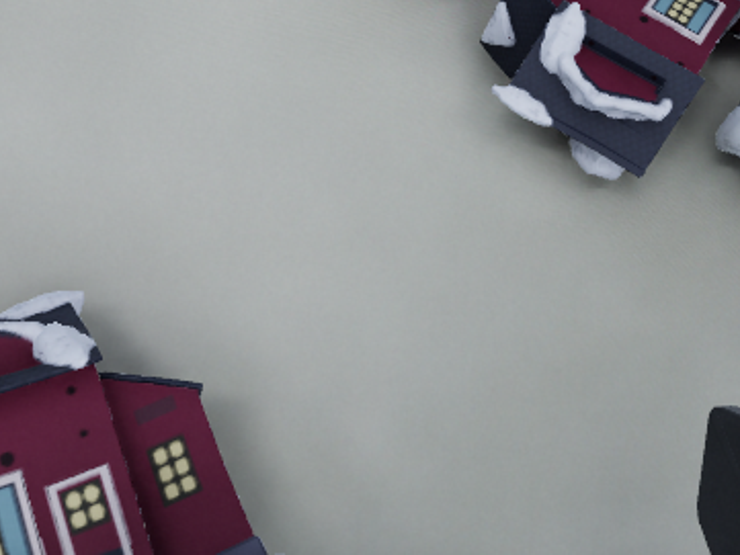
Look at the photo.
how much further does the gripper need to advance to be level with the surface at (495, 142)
0.284 meters
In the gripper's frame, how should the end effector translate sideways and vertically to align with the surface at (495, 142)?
right: 0.081 meters / down: 0.041 meters
